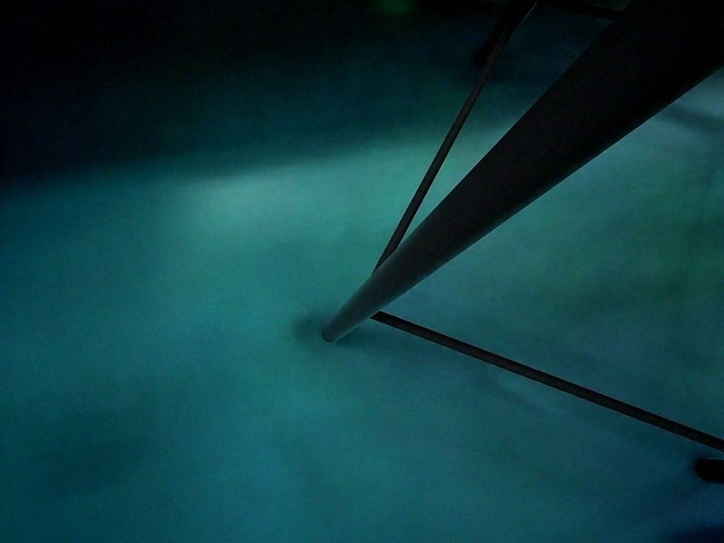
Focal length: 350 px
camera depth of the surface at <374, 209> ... 0.368 metres
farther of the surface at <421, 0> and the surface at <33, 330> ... the surface at <421, 0>
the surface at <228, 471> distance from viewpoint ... 0.310 metres
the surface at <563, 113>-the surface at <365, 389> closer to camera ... the surface at <563, 113>
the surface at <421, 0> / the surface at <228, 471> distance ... 0.564 metres
